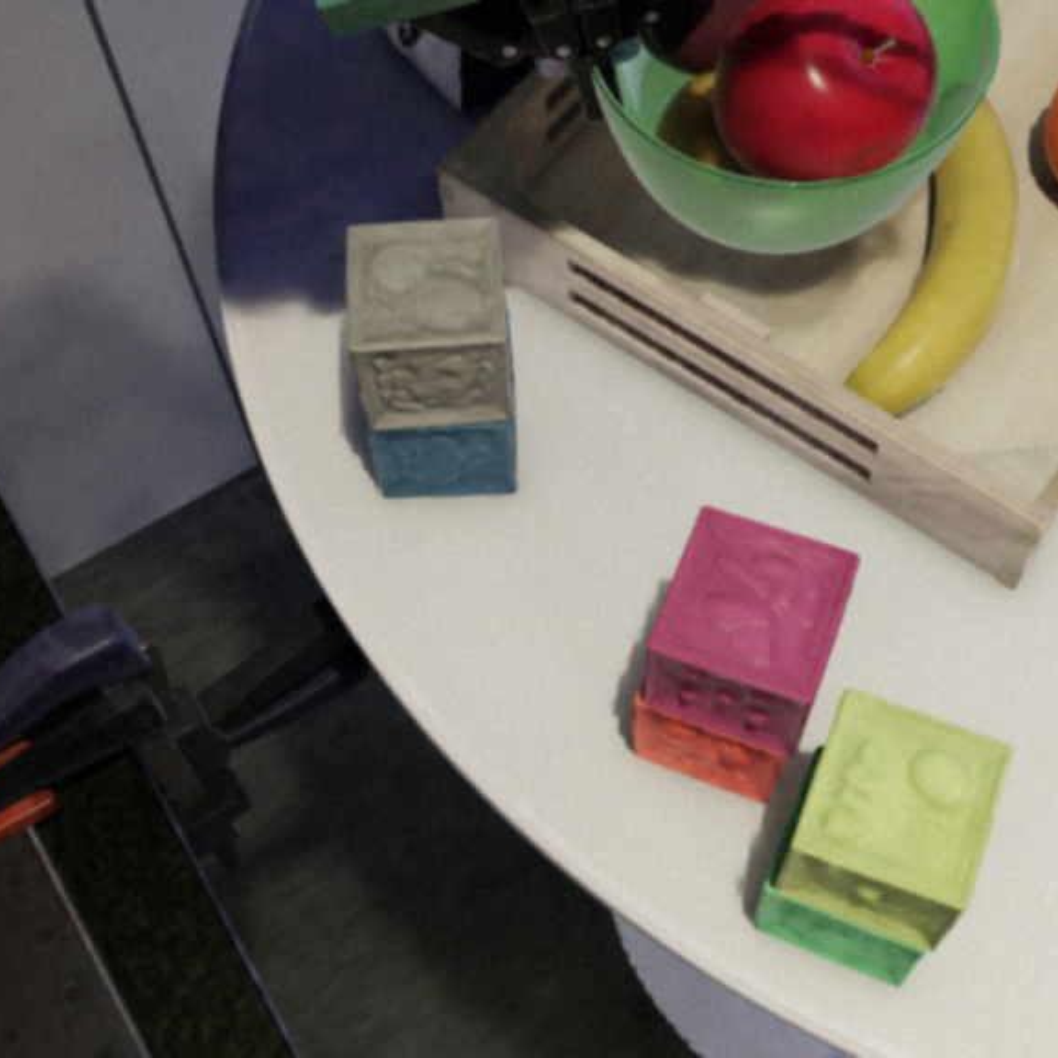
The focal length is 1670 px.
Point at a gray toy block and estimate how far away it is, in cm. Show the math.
Position in the image: (438, 368)
Edges: (419, 220), (434, 425)
Apparent size = √((434 - 419)² + (425 - 220)²) = 206 px
Actual size ≈ 7.5 cm
Distance from the camera = focal length · actual size / apparent size = 1670 · 7.5 / 206 = 60.8 cm
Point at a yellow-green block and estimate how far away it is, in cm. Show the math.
Position in the image: (915, 779)
Edges: (808, 790), (984, 852)
Apparent size = √((984 - 808)² + (852 - 790)²) = 187 px
Actual size ≈ 5.3 cm
Distance from the camera = focal length · actual size / apparent size = 1670 · 5.3 / 187 = 47.3 cm
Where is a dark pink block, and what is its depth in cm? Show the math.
Position in the image: (765, 586)
Edges: (710, 729), (780, 529)
Apparent size = √((780 - 710)² + (729 - 529)²) = 212 px
Actual size ≈ 7.3 cm
Distance from the camera = focal length · actual size / apparent size = 1670 · 7.3 / 212 = 57.5 cm
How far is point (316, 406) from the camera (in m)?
0.68
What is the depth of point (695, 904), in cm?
58.7
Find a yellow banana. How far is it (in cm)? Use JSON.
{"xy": [987, 213], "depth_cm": 67.3}
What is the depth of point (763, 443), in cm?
67.4
